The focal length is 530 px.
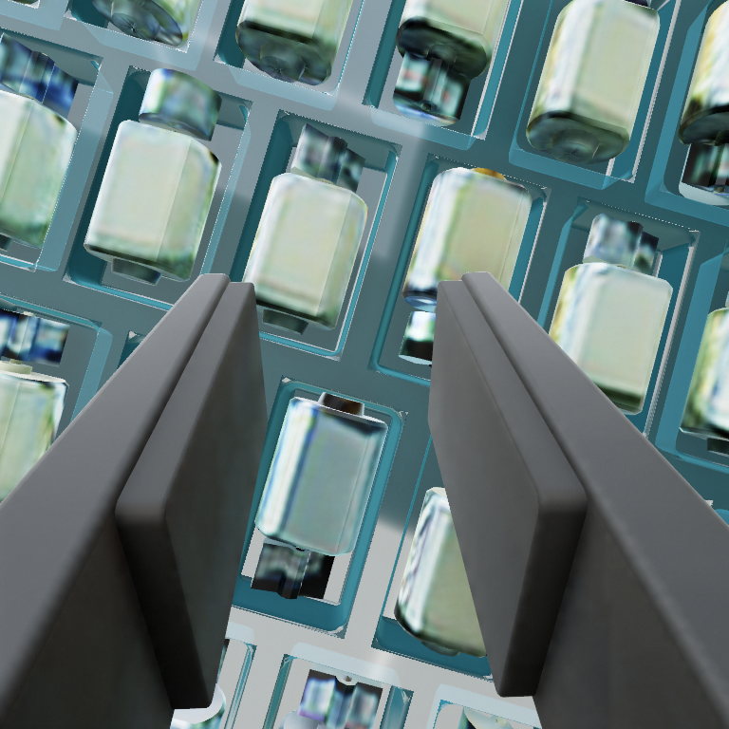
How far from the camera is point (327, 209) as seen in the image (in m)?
0.098

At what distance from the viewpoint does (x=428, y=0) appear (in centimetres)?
10.1

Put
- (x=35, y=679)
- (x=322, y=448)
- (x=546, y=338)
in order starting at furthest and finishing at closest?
(x=322, y=448)
(x=546, y=338)
(x=35, y=679)

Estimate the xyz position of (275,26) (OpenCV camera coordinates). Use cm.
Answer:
(-1.7, -6.4, 10.0)

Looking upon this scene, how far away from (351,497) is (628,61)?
9.7 centimetres

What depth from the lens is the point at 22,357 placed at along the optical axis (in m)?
0.103

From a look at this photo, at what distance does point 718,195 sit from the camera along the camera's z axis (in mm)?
110

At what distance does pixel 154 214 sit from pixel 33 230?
1.04 inches

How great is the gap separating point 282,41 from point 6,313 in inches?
2.93

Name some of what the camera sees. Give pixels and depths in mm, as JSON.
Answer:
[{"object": "silvery blue-grey block", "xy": [291, 511], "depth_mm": 96}, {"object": "motor", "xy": [307, 238], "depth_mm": 98}]

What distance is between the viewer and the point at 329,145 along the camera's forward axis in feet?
0.345

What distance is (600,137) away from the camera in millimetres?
104

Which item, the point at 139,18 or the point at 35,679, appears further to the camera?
the point at 139,18

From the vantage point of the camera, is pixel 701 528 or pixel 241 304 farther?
pixel 241 304

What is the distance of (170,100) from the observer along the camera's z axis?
0.100 meters

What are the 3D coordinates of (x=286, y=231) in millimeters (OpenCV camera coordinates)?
(-14, -25, 98)

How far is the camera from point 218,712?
10.0 cm

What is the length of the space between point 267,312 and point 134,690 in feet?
0.242
